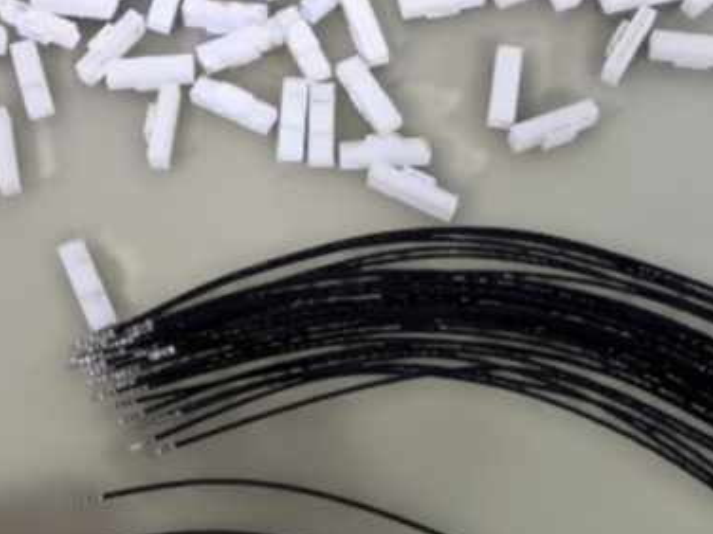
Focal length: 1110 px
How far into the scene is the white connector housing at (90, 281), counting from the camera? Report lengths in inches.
12.8in
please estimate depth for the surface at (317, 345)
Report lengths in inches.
12.8in
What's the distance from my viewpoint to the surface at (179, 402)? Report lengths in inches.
12.6in
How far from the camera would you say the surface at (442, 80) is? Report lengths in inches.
14.4in
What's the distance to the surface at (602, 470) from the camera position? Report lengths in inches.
12.4in
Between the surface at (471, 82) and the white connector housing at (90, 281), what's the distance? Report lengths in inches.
5.5in
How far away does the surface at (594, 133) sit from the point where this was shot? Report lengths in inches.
14.1in
